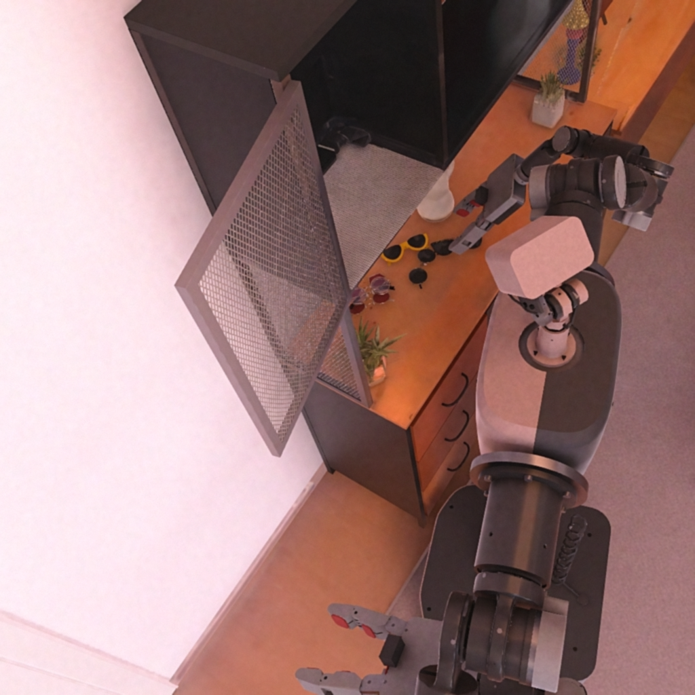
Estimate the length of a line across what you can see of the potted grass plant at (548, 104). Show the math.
Real size ≈ 15.9 cm
Opposite edges: (544, 126), (555, 72)
Size in the image = √((555 − 544)² + (126 − 72)²) = 55 px
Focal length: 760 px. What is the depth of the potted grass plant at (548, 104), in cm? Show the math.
Distance = focal length × real size / size in the image = 760 × 15.9 / 55 = 219.7 cm
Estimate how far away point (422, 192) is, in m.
1.59
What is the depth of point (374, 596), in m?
2.43
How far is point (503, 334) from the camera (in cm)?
110.6
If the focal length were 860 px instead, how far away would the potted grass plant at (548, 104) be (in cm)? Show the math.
Distance = focal length × real size / size in the image = 860 × 15.9 / 55 = 248.6 cm
